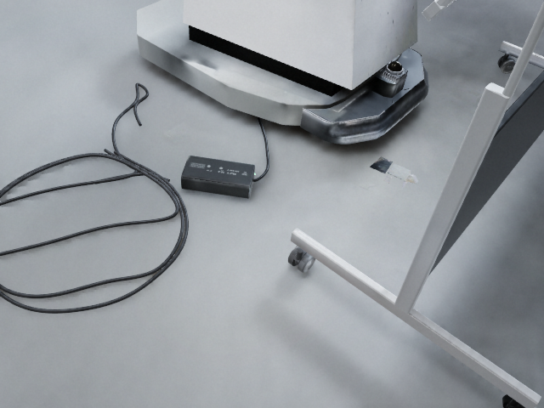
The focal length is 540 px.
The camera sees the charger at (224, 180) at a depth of 1.34 m.
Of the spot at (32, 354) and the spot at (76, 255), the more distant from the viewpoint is the spot at (76, 255).
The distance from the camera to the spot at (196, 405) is 0.98 m.
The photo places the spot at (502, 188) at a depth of 1.47 m.
